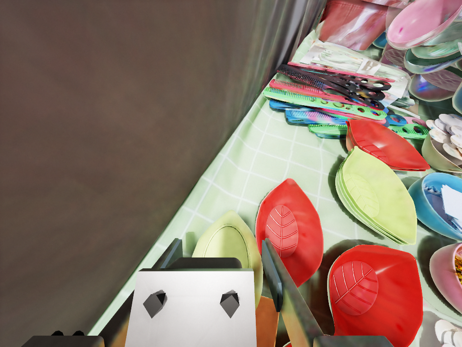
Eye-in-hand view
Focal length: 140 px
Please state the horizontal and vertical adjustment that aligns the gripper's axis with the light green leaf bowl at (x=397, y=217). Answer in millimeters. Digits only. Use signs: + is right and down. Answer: 200, -15
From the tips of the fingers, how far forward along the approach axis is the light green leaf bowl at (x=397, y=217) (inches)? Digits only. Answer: 1.4
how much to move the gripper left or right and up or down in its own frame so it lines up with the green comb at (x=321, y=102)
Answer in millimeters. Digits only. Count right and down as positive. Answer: 169, -180
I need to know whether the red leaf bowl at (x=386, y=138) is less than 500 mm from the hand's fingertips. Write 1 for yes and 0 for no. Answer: 1
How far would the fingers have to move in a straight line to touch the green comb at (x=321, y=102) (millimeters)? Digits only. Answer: 284
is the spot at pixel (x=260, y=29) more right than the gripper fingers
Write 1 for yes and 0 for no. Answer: 1
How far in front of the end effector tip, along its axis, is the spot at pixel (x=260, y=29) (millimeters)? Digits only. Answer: 61
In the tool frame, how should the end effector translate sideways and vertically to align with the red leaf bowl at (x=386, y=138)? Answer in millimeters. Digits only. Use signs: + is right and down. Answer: 253, -113
